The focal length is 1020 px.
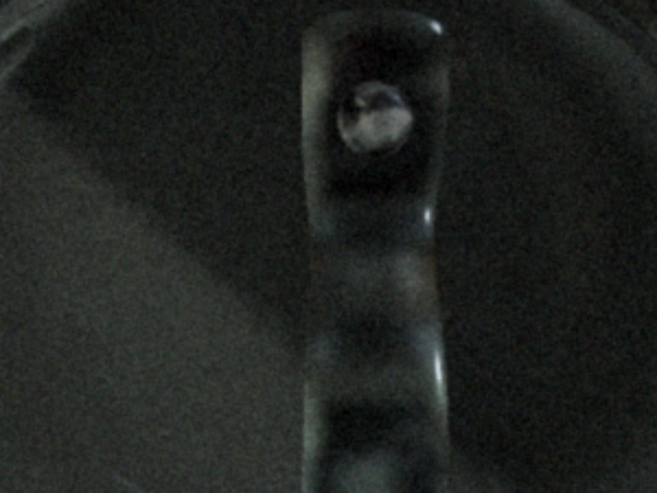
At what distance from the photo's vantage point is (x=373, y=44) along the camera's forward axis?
0.118 metres

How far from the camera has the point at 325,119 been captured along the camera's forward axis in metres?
0.121

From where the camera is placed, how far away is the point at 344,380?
10.8cm

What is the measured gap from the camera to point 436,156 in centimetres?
12.3

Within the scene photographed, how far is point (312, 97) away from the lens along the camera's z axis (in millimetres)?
120

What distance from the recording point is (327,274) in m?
0.117

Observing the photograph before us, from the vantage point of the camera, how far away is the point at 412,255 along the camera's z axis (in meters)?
0.119

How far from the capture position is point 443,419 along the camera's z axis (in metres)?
0.107

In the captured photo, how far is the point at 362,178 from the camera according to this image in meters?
0.123
